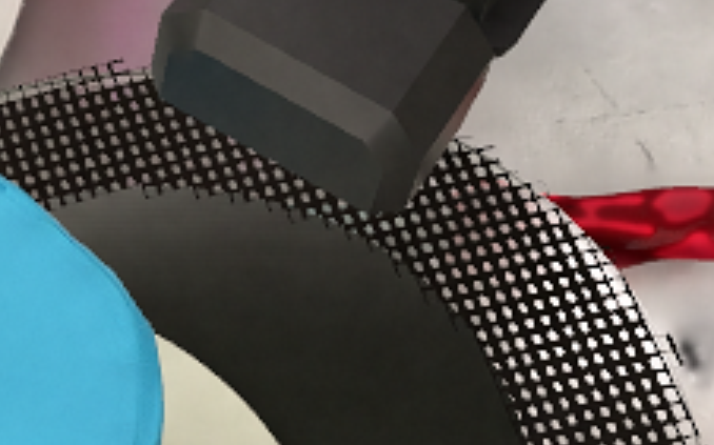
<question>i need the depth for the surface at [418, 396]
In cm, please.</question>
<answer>66.9</answer>
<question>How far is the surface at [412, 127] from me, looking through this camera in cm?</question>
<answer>53.1</answer>
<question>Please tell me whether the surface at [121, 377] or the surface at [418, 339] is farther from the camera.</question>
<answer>surface at [418, 339]</answer>
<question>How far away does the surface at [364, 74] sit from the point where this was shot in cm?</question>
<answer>53.1</answer>
